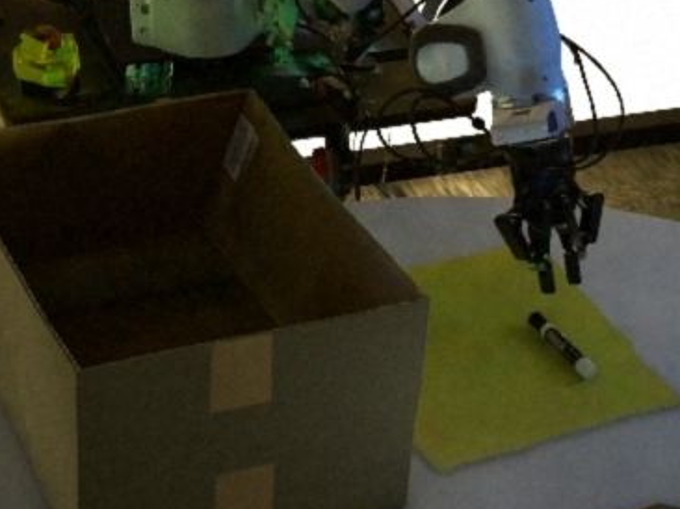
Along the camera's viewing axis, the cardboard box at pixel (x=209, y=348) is 175 cm out.
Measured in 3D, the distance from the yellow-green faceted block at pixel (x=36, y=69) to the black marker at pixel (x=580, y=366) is 81 cm.
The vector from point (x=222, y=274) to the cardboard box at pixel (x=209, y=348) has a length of 53 cm.
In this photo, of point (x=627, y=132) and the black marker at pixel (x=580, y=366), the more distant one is point (x=627, y=132).
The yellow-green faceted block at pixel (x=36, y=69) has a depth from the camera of 245 cm.
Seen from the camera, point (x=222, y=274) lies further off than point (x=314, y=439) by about 42 cm.
